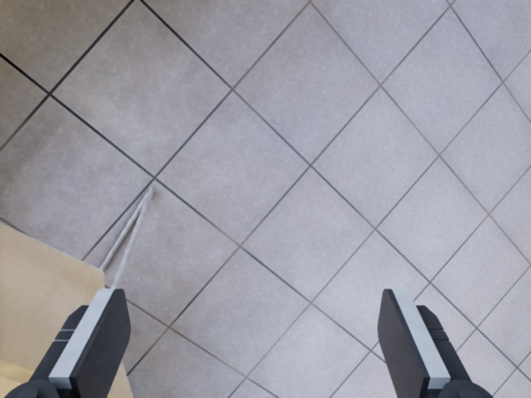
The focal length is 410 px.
fingertip plane to the spot at pixel (6, 264) = 21.2 cm
the spot at pixel (1, 238) depth value = 46.5 cm
tool tip to the spot at pixel (41, 336) = 22.5 cm
the spot at pixel (1, 238) horizontal side vs hand = left
